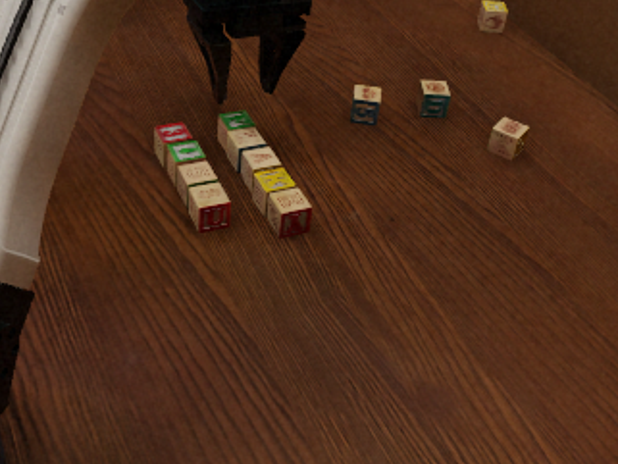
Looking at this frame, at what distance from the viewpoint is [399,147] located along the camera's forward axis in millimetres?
932

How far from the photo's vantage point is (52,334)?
692mm

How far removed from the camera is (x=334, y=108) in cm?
97.7

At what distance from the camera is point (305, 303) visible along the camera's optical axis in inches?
29.25

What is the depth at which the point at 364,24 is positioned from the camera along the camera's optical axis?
1137 millimetres

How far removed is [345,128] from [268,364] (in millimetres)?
345

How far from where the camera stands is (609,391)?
699 mm

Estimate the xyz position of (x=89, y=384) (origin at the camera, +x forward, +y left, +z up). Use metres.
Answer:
(0.658, 0.161, -0.112)

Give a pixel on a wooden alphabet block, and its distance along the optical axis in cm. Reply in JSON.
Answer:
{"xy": [293, 212], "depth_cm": 78.8}

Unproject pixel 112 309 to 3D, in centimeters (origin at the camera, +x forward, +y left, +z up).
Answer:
(71.8, 15.7, -6.2)

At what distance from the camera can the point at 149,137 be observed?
35.56 inches

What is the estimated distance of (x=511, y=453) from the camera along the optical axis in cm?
64.5

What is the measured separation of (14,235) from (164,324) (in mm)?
249
